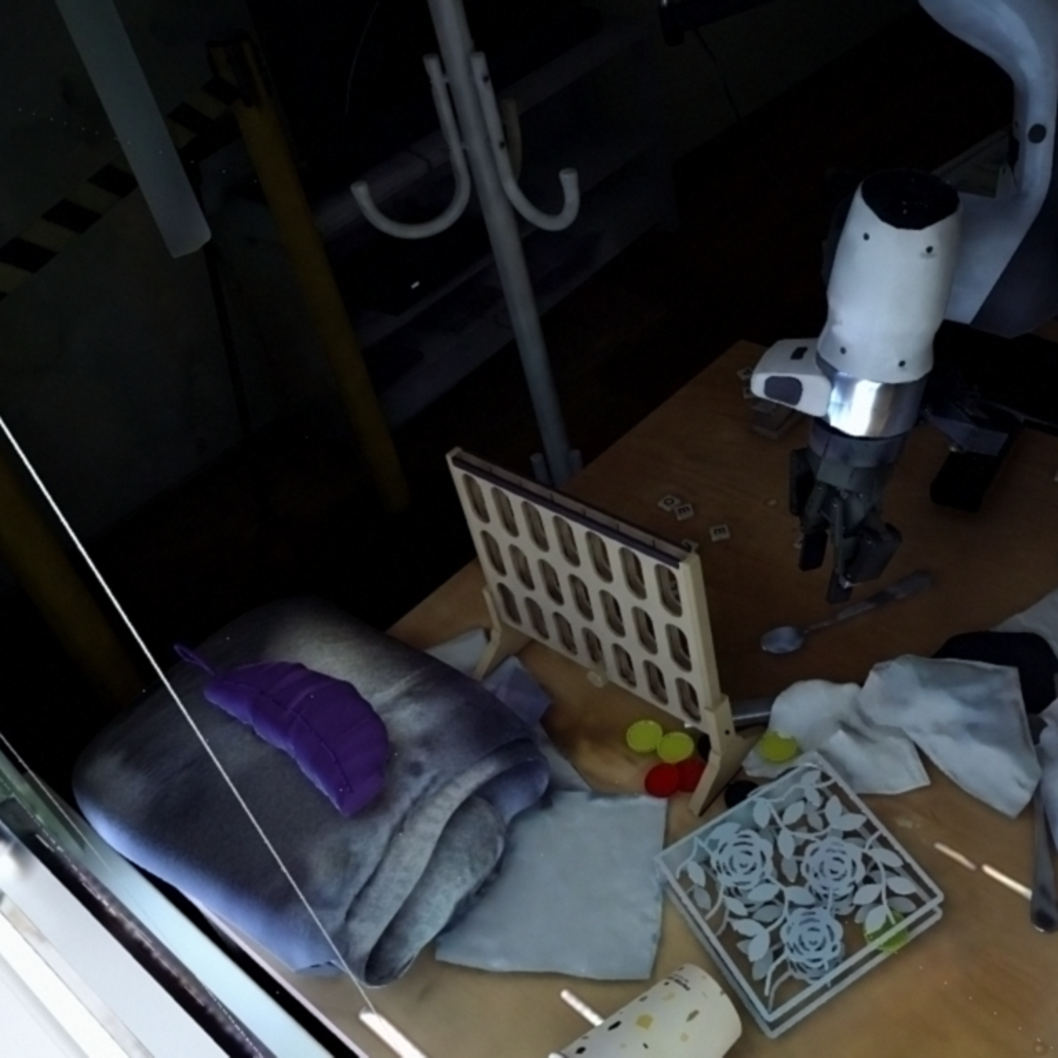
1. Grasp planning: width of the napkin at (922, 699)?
I'd estimate 142 mm.
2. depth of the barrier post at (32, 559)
Close to 1442 mm.
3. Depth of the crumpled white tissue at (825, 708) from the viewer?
The camera is 971 mm from the crumpled white tissue at (825, 708).
